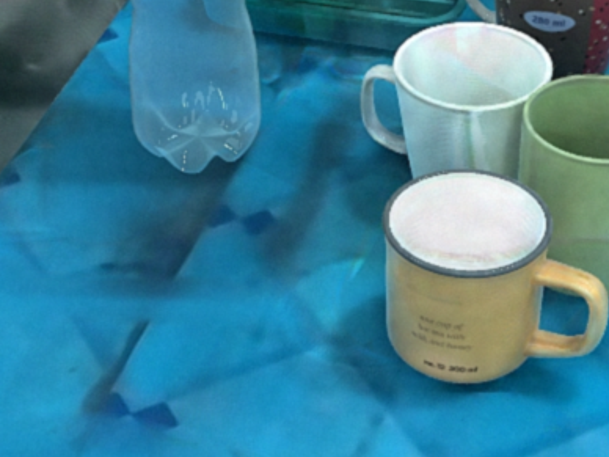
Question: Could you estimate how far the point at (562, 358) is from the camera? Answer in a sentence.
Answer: As far as I can tell, the point at (562, 358) is 88.3 centimeters from the camera.

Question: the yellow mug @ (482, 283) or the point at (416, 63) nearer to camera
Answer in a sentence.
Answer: Checking the yellow mug @ (482, 283) against the point at (416, 63), the one with less depth is the yellow mug @ (482, 283).

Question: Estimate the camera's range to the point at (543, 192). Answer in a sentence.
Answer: The distance from the camera to the point at (543, 192) is 88.7 centimeters.

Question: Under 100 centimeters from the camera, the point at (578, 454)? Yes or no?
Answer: Yes

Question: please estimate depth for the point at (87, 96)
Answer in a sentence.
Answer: Along the camera's viewing axis, the point at (87, 96) is 108.0 centimeters out.

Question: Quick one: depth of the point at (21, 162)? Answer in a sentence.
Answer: The estimated depth of the point at (21, 162) from the camera is 102.6 centimeters.

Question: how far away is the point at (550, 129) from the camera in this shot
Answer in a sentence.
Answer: Measured from the camera, the point at (550, 129) is 93.1 centimeters away.

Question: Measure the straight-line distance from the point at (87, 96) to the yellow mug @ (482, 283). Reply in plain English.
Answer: Straight-line distance, the point at (87, 96) to the yellow mug @ (482, 283): 36.7 centimeters.

